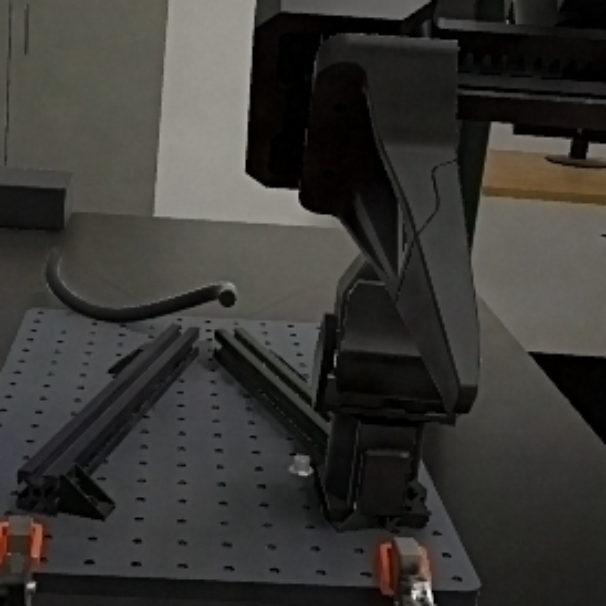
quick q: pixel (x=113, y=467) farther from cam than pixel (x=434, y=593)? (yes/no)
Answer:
Yes.
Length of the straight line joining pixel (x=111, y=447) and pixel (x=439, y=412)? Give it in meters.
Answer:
~0.217 metres.
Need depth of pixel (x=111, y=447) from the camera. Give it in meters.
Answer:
~0.732 metres.
